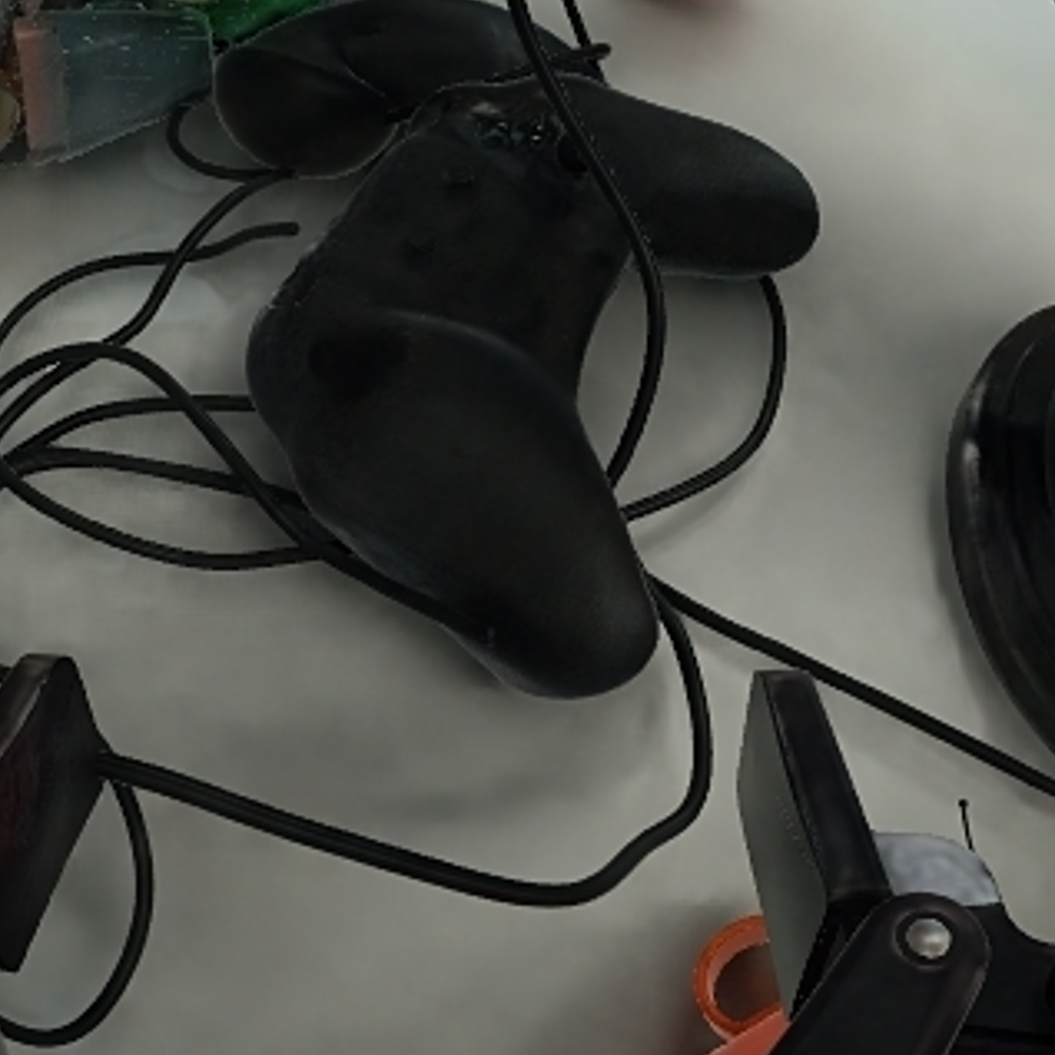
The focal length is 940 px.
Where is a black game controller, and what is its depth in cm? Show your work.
Position in the image: (499, 286)
Opposite edges: (252, 405), (580, 386)
Size in pixels = √((580 - 252)² + (405 - 386)²) = 329 px
Actual size ≈ 6.8 cm
Distance from the camera = focal length · actual size / size in pixels = 940 · 6.8 / 329 = 19.4 cm
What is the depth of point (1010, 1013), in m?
0.06
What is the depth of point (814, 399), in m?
0.24
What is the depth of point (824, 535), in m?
0.22
